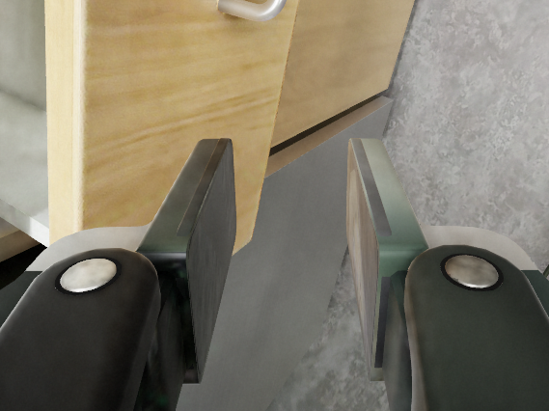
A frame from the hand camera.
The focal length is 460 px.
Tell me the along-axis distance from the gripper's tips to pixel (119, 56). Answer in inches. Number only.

3.5

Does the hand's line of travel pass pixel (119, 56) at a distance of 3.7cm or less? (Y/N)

N

